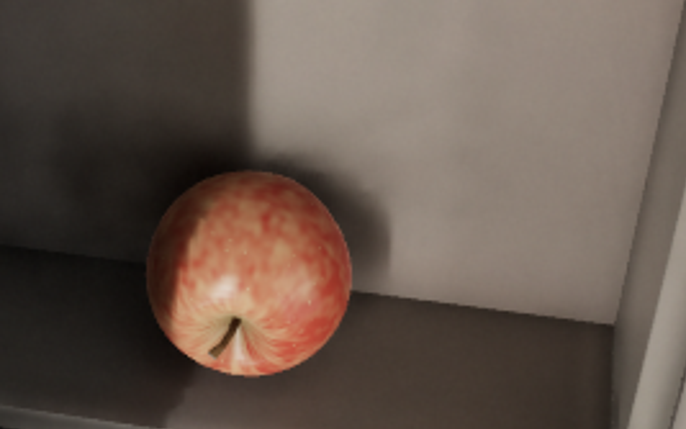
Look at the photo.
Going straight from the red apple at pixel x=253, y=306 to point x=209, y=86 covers 3.5 inches.
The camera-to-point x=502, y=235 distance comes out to 26.9 inches.
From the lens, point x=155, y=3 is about 24.4 inches away.
